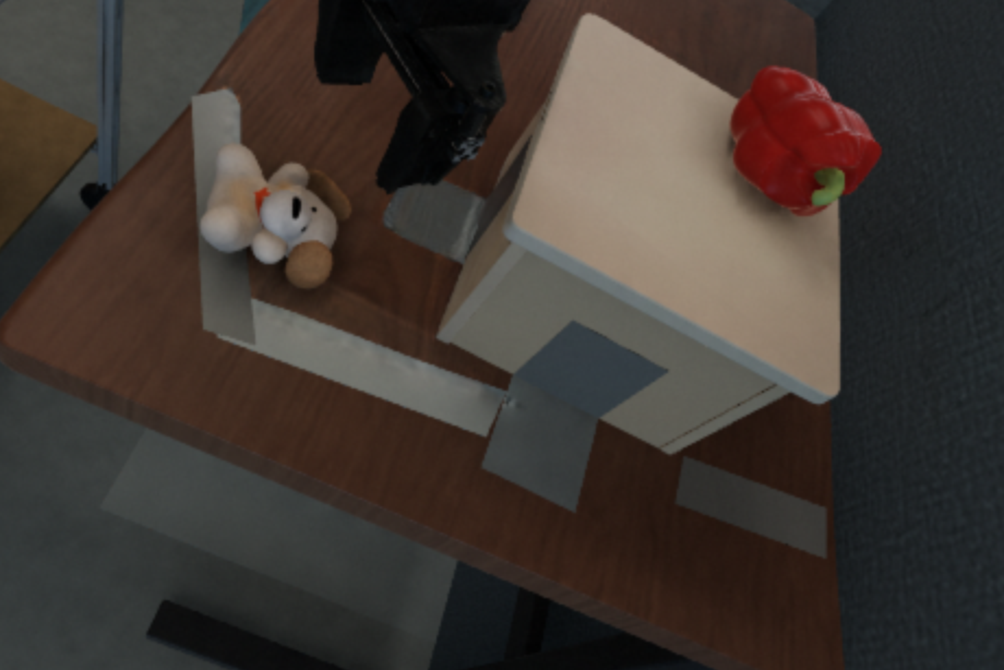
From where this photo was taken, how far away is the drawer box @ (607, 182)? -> 29.9 cm
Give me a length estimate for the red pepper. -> 6.3 cm
